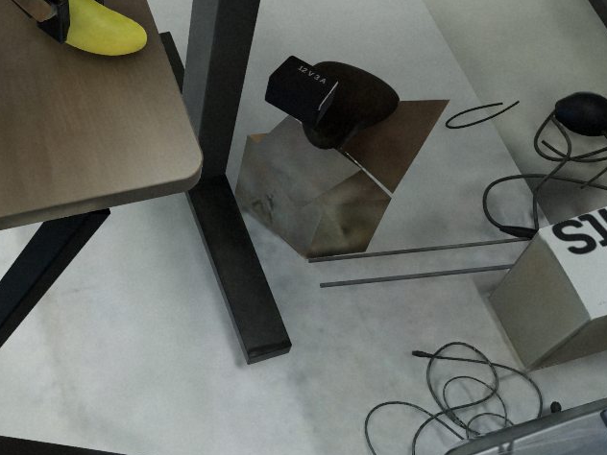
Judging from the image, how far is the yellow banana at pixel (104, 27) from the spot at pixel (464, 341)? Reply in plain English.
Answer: The yellow banana at pixel (104, 27) and the spot at pixel (464, 341) sit about 2.9 feet from each other.
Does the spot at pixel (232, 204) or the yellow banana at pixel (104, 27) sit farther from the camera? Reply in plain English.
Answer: Of the spot at pixel (232, 204) and the yellow banana at pixel (104, 27), the one with the larger depth is the spot at pixel (232, 204).
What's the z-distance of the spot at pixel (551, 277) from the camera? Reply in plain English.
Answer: The spot at pixel (551, 277) sits 4.0 feet from the camera.
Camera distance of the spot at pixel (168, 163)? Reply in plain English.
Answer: Seen from the camera, the spot at pixel (168, 163) lies at a depth of 1.8 feet.
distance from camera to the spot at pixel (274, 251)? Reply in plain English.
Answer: From where the picture was taken, the spot at pixel (274, 251) is about 4.4 feet away.
